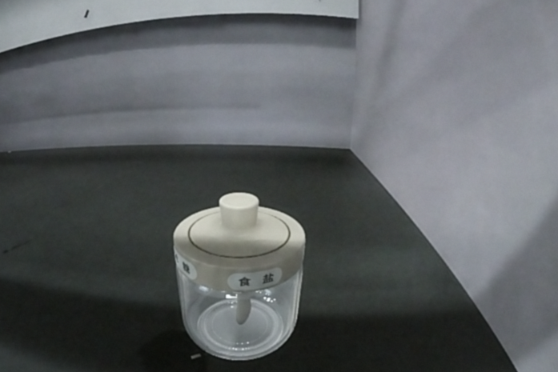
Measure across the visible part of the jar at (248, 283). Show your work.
Real size ≈ 7.2 cm
Edge pixels: (177, 283), (301, 283)
Size in pixels = 301 - 177 = 124 px
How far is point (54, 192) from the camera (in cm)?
49.1
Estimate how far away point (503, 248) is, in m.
0.201
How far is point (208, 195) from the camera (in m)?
0.469
